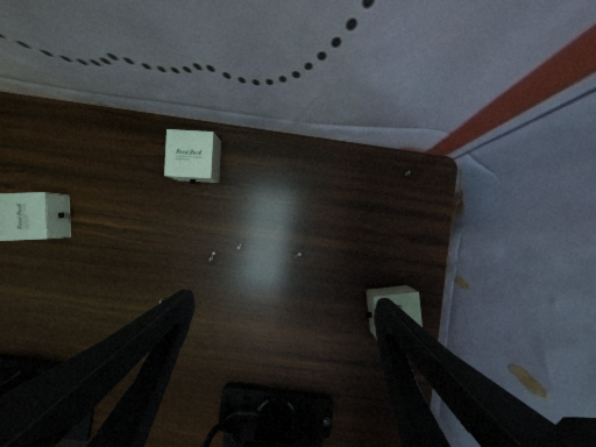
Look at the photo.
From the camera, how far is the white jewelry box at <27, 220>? I'd estimate 31.1cm.
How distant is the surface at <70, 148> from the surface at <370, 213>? ~56.4cm
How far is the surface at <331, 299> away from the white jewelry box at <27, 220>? About 52.7cm apart.
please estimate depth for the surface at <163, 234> About 34.9cm.
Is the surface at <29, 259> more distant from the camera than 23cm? Yes.
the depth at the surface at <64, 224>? Roughly 33.7cm from the viewpoint.
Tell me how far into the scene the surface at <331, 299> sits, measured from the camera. Maybe 35.3cm.
